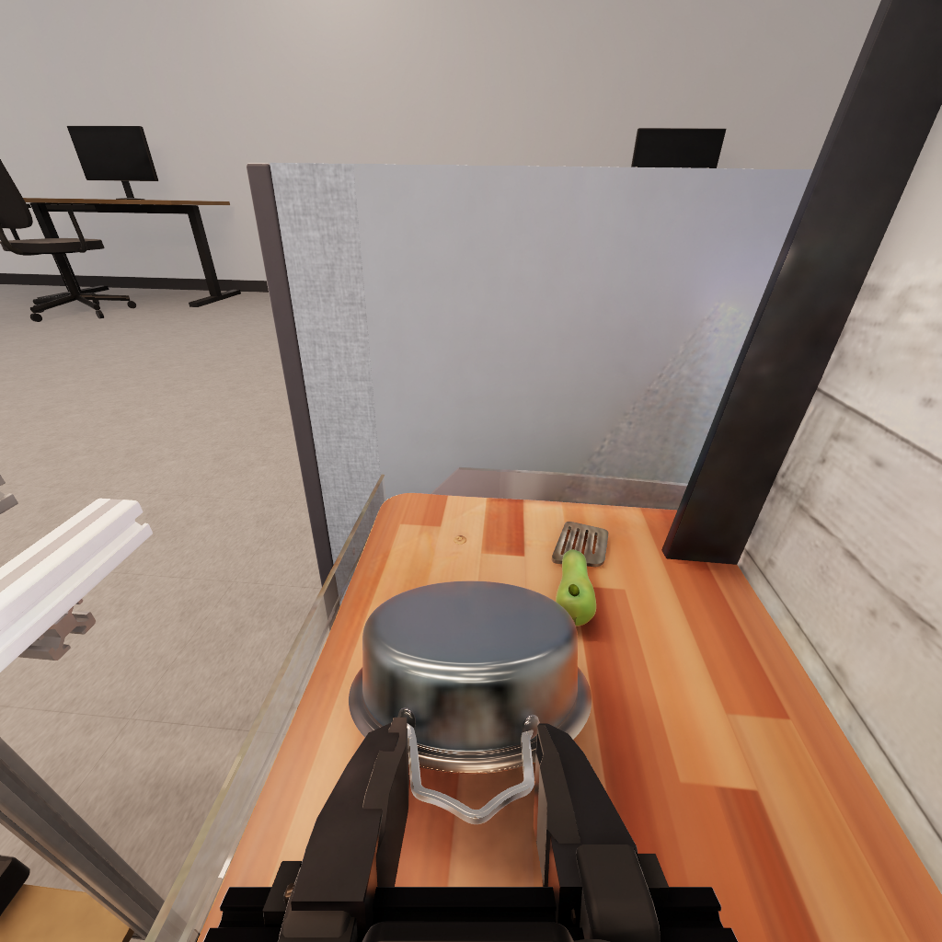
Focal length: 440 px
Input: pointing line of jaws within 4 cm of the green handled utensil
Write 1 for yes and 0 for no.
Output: 0
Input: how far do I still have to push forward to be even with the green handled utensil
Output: About 10.5 cm
